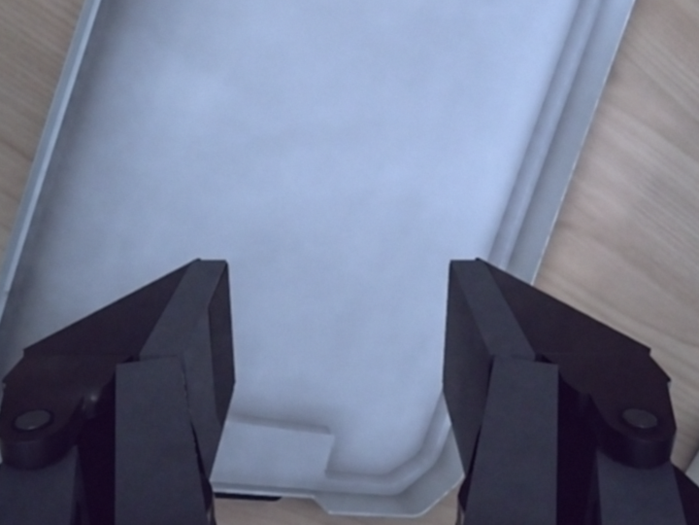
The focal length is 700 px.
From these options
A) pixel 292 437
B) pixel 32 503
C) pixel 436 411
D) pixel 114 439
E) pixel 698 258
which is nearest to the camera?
pixel 32 503

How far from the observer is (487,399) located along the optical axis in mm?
82

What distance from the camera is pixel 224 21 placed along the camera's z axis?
20.6cm

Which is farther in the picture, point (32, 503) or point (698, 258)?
point (698, 258)

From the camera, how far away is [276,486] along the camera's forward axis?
0.245m

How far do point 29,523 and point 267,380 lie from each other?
174 mm

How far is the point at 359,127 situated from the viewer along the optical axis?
240 mm

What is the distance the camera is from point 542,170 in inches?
11.20

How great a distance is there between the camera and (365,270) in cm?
25.5

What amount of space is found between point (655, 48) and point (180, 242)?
0.217 meters

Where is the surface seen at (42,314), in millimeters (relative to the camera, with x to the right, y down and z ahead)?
(-87, 15, 195)

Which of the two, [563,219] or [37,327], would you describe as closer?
[37,327]

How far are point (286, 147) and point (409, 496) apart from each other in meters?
0.147

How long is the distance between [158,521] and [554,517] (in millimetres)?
36

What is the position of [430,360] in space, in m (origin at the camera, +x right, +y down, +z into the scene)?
(0.033, 0.040, 0.283)

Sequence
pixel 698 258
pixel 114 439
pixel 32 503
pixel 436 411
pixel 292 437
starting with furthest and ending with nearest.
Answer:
pixel 698 258, pixel 436 411, pixel 292 437, pixel 114 439, pixel 32 503

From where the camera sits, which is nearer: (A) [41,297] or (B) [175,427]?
(B) [175,427]

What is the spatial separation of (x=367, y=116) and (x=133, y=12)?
84mm

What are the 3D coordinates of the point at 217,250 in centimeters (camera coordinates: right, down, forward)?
(-4.2, -0.4, 22.0)

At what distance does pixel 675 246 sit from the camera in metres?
0.309

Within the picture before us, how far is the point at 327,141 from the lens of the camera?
234mm

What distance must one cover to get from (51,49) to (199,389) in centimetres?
19.2

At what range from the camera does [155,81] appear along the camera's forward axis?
198mm
